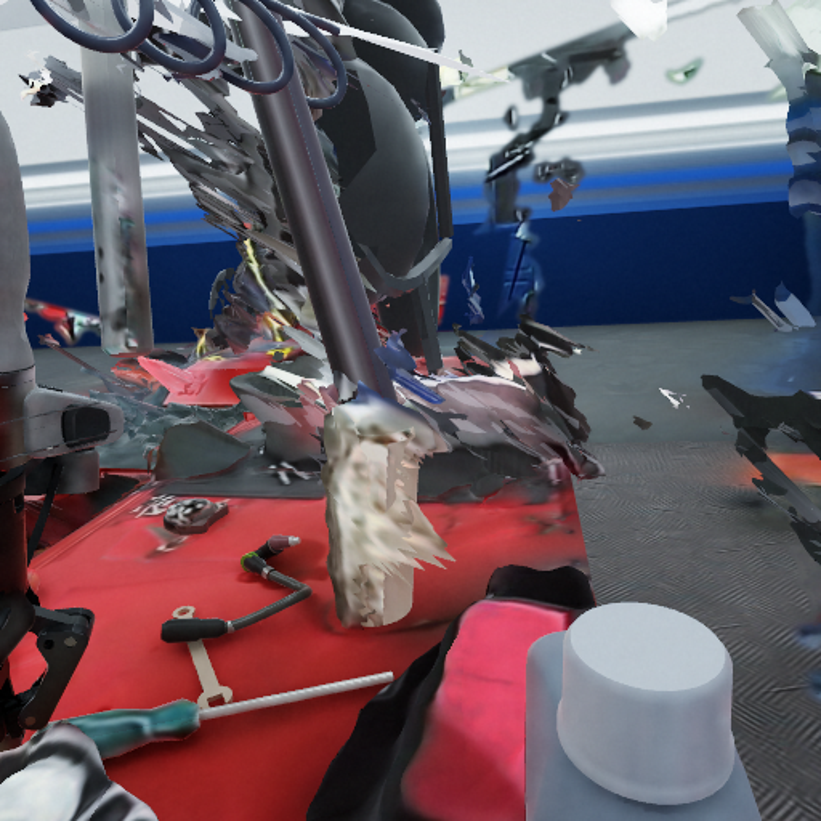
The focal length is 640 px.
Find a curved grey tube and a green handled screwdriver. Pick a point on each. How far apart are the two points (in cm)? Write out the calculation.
Curved grey tube: at (196, 626), depth ≈ 51.6 cm
Green handled screwdriver: at (146, 728), depth ≈ 40.9 cm
Difference across the image ≈ 3.0 cm
Depth difference = 51.6 − 40.9 = 10.7 cm
Distance = √(difference across the image² + depth difference²) = √(3.0² + 10.7²) = 11.1 cm
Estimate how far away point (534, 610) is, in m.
0.459
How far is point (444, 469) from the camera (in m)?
0.812
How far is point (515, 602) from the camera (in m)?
0.467
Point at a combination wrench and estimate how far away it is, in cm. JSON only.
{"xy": [194, 647], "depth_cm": 51.6}
